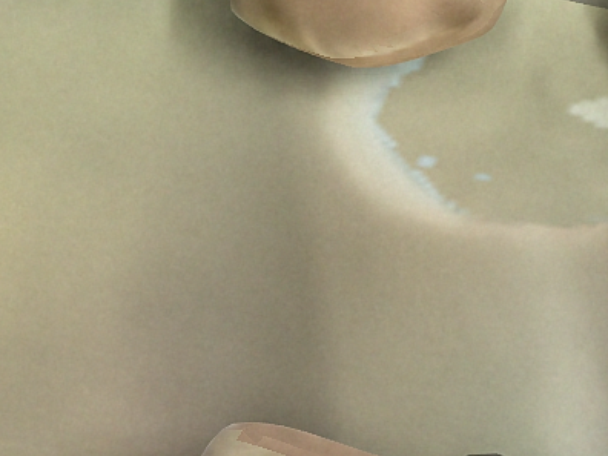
Point (x=66, y=269) has a depth from the camera of 0.152 m.
The distance between the camera and point (x=3, y=275) comes out to 0.150 m.
The estimated depth of point (x=396, y=238) from the camera is 0.161 m.
Relative to the camera, point (x=424, y=138) sits at a depth of 0.170 m.
